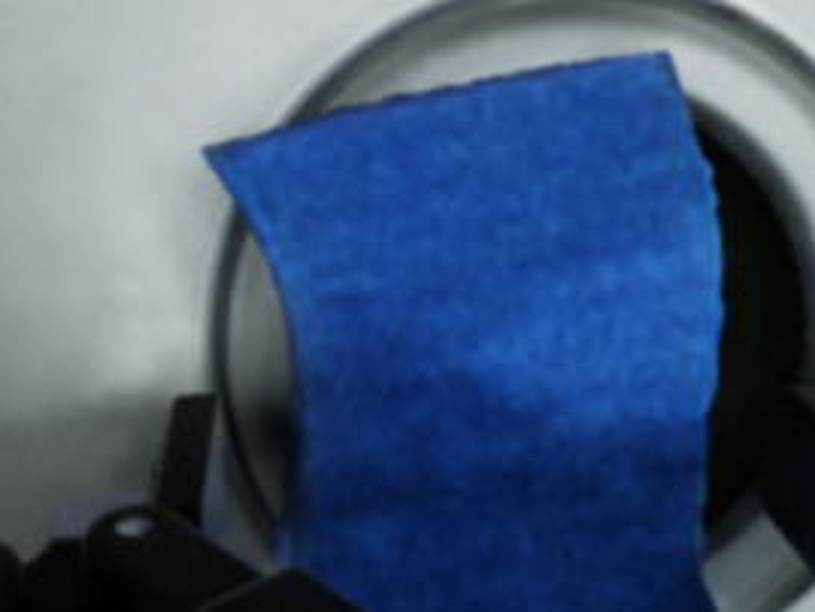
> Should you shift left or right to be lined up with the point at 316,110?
Left!
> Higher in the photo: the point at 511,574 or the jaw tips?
The jaw tips
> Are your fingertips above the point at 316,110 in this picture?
No
